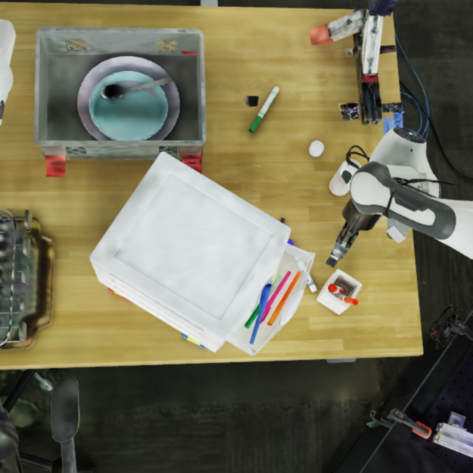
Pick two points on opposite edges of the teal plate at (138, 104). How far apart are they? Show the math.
Real size ≈ 19.0 cm
Opposite edges: (89, 105), (167, 105)
Size in the image = 167 − 89 = 78 px
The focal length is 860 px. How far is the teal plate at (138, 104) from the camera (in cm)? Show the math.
Depth = focal length × real size ÷ size in the image = 860 × 19.0 ÷ 78 = 209.5 cm
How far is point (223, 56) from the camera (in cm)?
218.4
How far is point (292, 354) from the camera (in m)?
2.021
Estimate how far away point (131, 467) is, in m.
2.653
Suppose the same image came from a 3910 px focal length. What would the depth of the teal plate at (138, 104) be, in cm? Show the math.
Depth = focal length × real size ÷ size in the image = 3910 × 19.0 ÷ 78 = 952.4 cm
